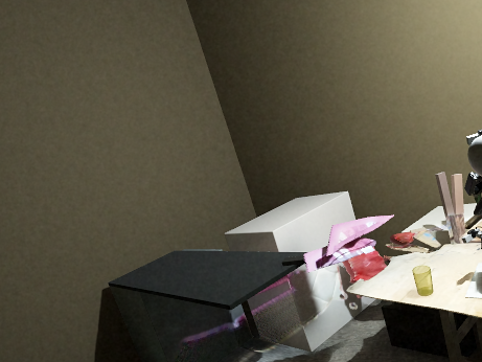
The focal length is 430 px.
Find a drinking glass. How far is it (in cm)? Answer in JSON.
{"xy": [420, 280], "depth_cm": 152.6}
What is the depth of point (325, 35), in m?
2.468
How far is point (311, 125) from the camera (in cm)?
280.1
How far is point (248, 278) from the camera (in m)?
1.901
